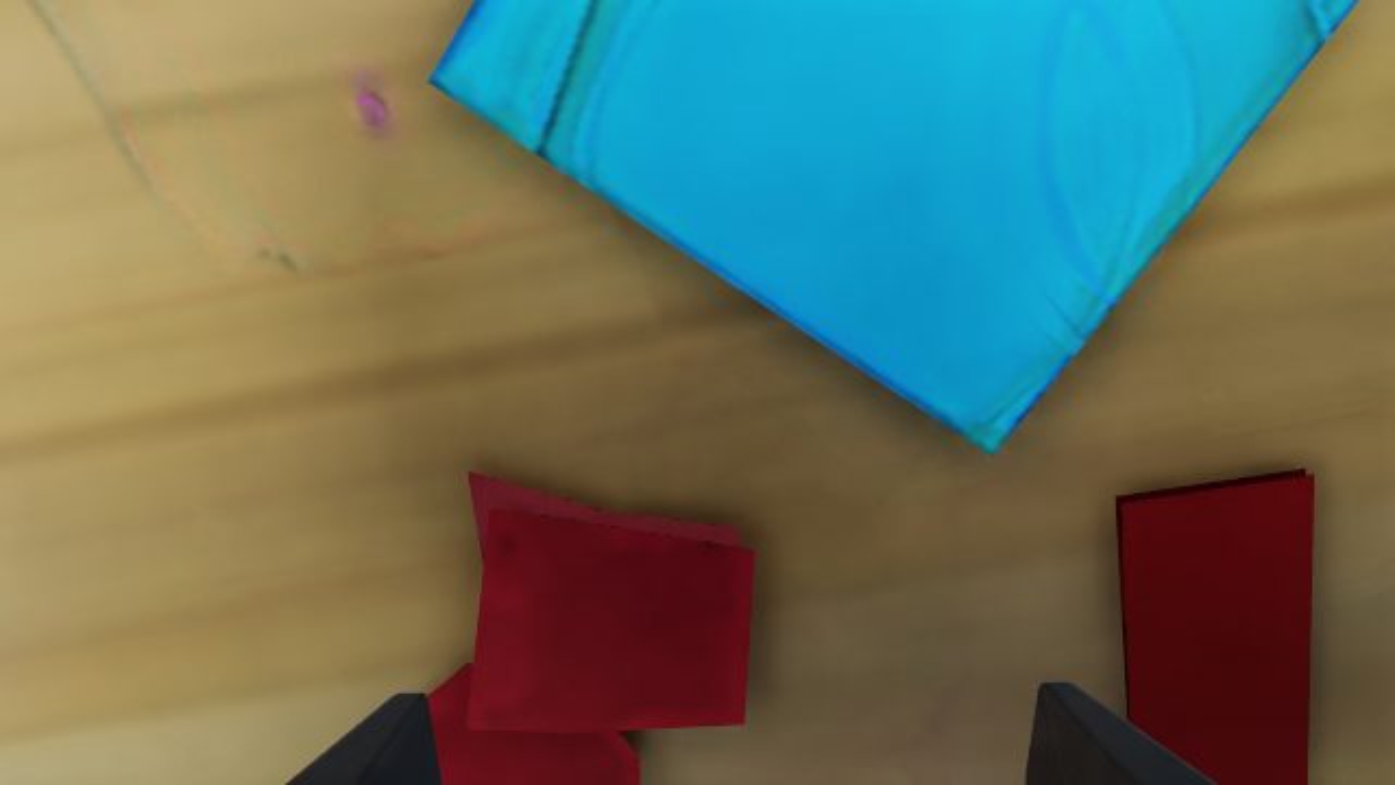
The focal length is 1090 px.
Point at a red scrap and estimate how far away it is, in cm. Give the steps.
Location: (554, 663)
Edge pixels: (477, 617), (749, 646)
Apparent span = sqrt((749 - 477)**2 + (646 - 617)**2) = 274 px
Physical span ~ 4.1 cm
Distance from the camera = focal length * physical span / apparent span = 1090 * 4.1 / 274 = 16.3 cm
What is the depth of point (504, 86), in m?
0.138
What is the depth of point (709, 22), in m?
0.136
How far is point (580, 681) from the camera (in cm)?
16.4
